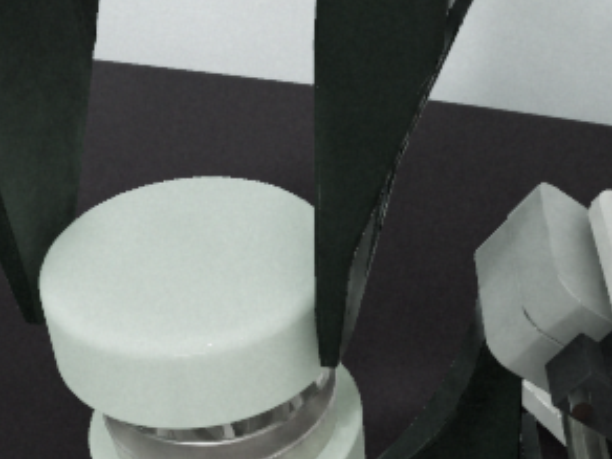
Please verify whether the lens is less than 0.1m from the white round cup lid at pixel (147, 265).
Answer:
No.
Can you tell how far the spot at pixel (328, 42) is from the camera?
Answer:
About 0.202m.
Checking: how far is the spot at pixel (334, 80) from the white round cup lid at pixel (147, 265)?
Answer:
~0.065m
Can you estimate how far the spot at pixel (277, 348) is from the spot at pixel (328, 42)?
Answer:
It's about 0.063m.
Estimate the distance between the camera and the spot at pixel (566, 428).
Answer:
Around 0.307m.
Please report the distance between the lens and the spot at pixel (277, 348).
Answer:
About 0.236m.
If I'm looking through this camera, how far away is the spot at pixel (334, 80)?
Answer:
Approximately 0.206m.
